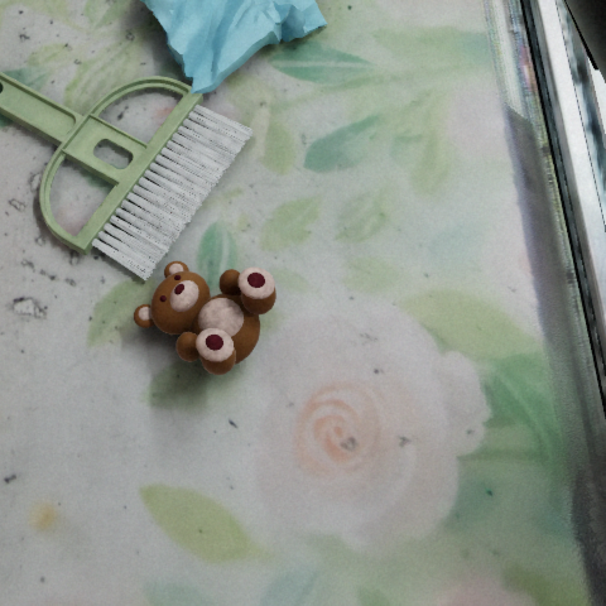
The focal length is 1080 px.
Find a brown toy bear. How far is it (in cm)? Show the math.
Position in the image: (219, 317)
Edges: (164, 272), (258, 339)
Span in pixels = √((258 - 164)² + (339 - 272)²) = 115 px
Physical span ≈ 5.6 cm
Depth = focal length × physical span / span in pixels = 1080 × 5.6 / 115 = 52.6 cm
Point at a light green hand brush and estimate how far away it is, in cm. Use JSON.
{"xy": [20, 109], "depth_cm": 56.2}
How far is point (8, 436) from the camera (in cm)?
49.8
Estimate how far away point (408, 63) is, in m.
0.566
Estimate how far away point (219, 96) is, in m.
0.565
